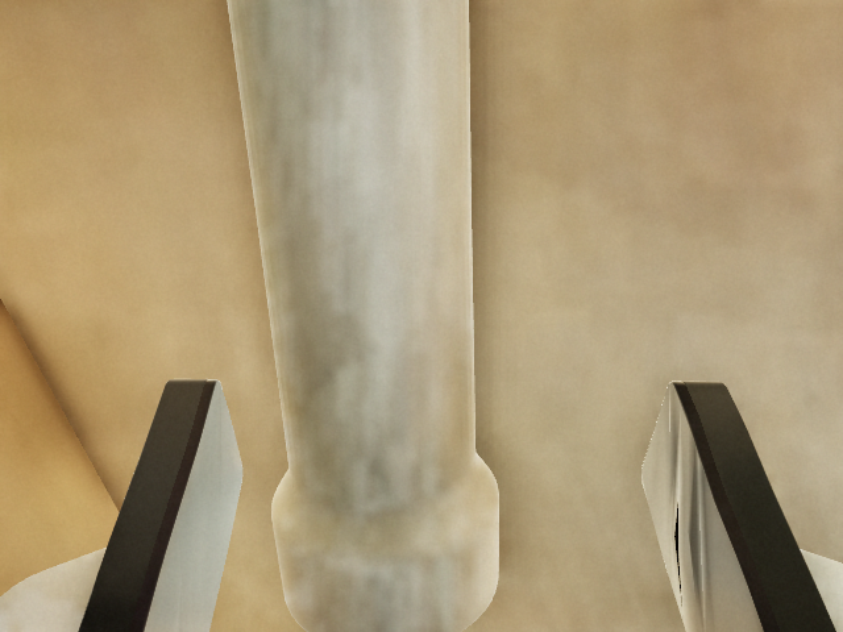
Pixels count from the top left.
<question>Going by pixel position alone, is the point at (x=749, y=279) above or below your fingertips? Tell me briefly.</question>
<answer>In the image, the point at (x=749, y=279) is above the fingertips.</answer>
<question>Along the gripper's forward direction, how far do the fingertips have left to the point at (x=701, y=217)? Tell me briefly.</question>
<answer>The point at (x=701, y=217): 0.037 m.</answer>
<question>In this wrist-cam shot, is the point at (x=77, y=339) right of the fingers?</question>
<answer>no</answer>
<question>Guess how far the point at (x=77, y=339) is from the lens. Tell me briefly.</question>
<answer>Depth: 0.152 m.</answer>
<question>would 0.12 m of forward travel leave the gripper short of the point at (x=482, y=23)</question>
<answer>no</answer>
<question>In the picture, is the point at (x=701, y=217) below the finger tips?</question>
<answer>No.</answer>
